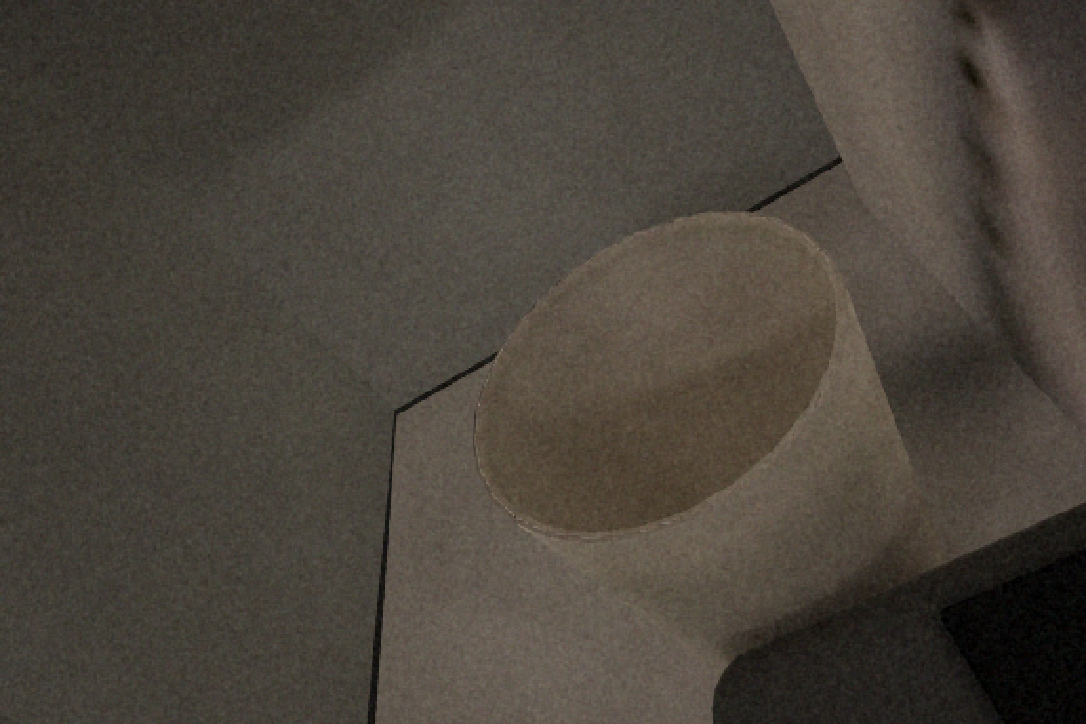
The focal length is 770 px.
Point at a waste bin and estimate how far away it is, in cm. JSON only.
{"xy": [730, 473], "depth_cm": 68.8}
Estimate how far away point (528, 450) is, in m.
0.554
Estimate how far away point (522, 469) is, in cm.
53.5
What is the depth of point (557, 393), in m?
0.591
